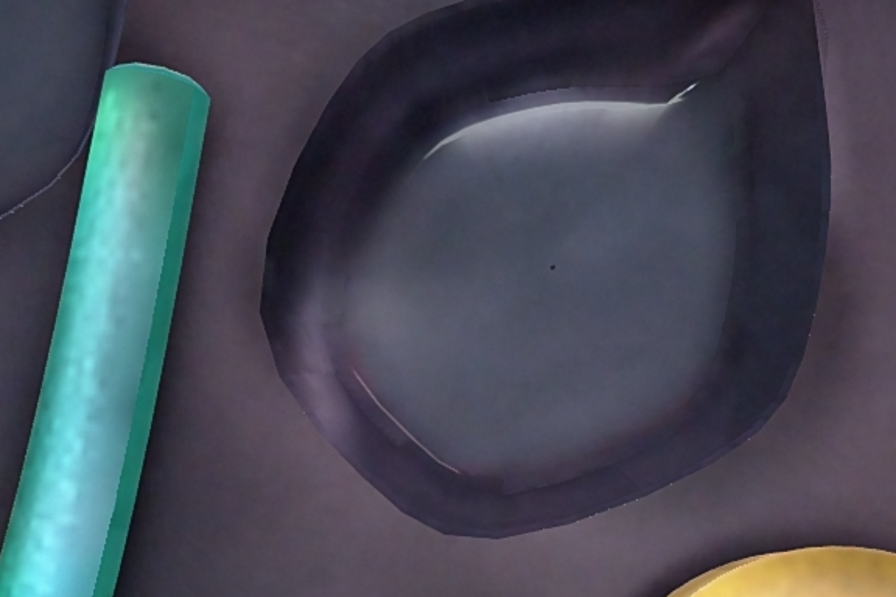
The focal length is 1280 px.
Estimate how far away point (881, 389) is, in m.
0.166
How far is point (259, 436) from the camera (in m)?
0.166
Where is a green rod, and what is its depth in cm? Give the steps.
Location: (128, 263)
Opposite edges: (18, 486), (131, 516)
Size in the image = √((131 - 18)² + (516 - 486)²) = 117 px
Actual size ≈ 1.4 cm
Depth = focal length × actual size / size in the image = 1280 × 1.4 / 117 = 15.3 cm
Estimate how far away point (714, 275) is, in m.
0.186
